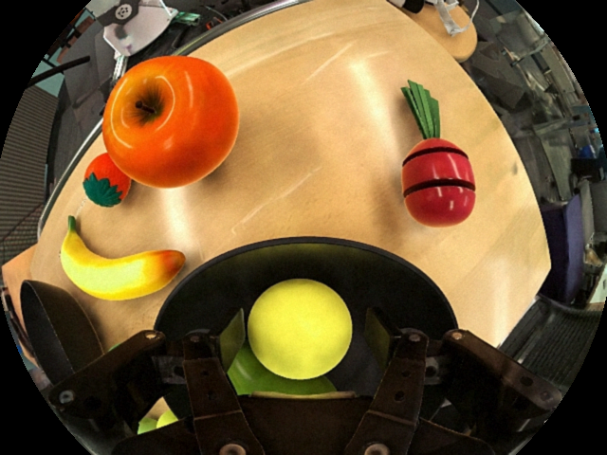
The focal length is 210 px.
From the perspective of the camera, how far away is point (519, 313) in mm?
144

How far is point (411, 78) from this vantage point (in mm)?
147

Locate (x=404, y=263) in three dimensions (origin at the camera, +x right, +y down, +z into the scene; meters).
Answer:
(0.041, 0.015, 0.079)

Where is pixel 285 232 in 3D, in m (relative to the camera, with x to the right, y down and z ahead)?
(-0.013, 0.004, 0.145)

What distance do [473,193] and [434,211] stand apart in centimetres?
2.9

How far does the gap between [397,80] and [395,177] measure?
97mm

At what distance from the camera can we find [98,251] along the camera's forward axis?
0.144 metres

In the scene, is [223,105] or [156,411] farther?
[156,411]

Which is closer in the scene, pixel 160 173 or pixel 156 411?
pixel 160 173

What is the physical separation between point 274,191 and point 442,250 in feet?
0.451

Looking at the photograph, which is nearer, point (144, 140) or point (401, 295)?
point (144, 140)

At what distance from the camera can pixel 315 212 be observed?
145mm

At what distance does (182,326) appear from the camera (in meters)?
0.100

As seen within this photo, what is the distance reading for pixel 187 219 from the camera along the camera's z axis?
14.5cm

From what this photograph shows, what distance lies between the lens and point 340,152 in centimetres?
14.6

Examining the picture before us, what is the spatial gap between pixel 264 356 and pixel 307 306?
0.034m

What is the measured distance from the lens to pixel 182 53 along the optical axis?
172mm

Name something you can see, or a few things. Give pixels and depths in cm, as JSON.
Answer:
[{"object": "yellow-green ball", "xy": [286, 320], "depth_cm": 8.9}, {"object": "black bowl", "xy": [93, 344], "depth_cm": 12.1}, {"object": "yellow banana", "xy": [97, 279], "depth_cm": 10.8}, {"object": "orange-red toy apple", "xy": [184, 112], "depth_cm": 6.8}]
